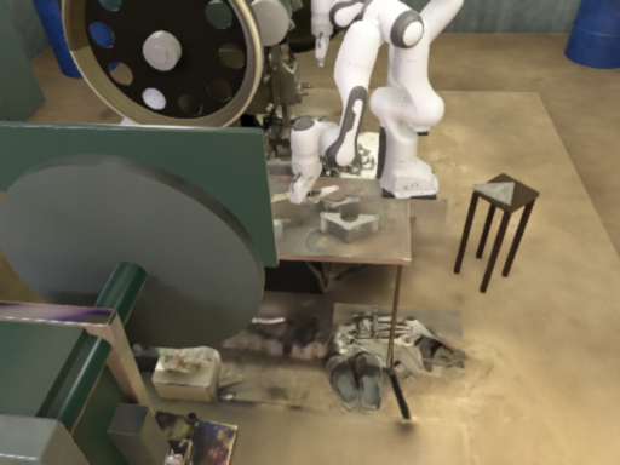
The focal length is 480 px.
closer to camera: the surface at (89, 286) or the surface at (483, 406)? The surface at (89, 286) is the nearer one.
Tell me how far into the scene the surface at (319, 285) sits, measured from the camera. Depth: 248 cm.
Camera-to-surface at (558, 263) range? 262 cm from the camera.
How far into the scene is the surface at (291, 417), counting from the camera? 204 cm.
